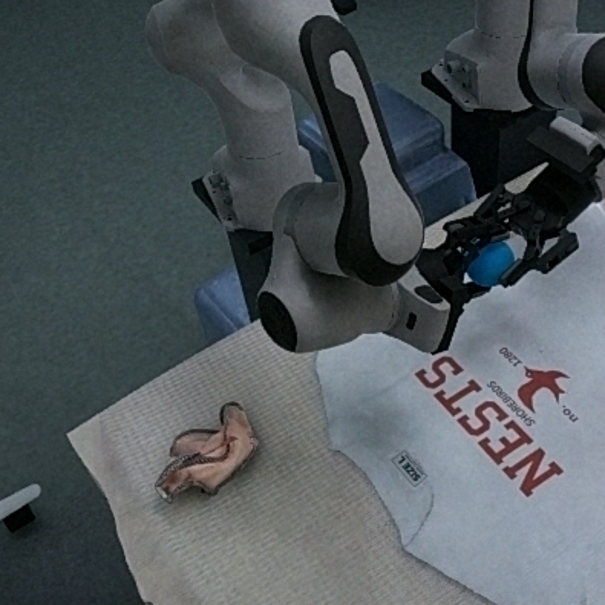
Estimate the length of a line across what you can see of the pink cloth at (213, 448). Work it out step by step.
True span ~ 15.2 cm
Edge pixels: (161, 497), (246, 419)
Span in pixels = sqrt((246 - 161)**2 + (497 - 419)**2) = 115 px
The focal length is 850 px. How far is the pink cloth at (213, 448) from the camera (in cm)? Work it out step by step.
Distance = focal length * true span / span in pixels = 850 * 15.2 / 115 = 112.3 cm
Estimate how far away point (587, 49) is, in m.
1.02
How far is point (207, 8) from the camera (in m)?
1.12
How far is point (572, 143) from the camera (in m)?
1.03
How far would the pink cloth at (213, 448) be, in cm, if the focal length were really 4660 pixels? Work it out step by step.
Distance = focal length * true span / span in pixels = 4660 * 15.2 / 115 = 615.9 cm
